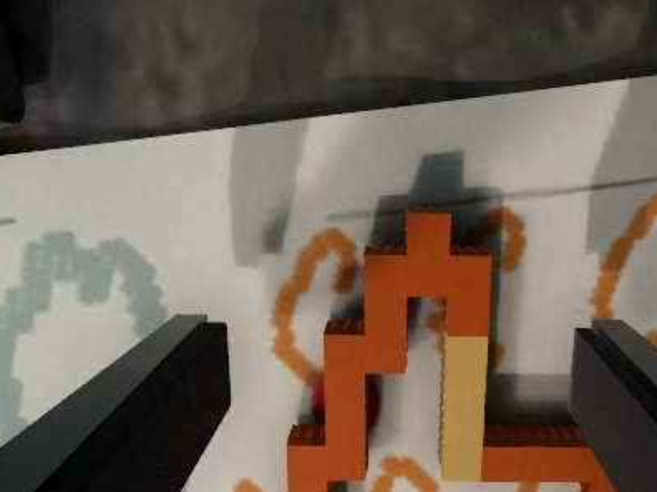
the move, not forward, that aims the claw at pixel (284, 2) in millimetres? Answer in JSON. Positive means right and down. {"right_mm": -16, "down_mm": -49}
What forward distance along the tool axis separates the fingertips from pixel (284, 2) in millimetres? Answer in JSON. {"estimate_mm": 17}
I want to know the distance between the gripper fingertips and pixel (473, 254). (in millimetres) Answer in JSON. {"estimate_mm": 19}
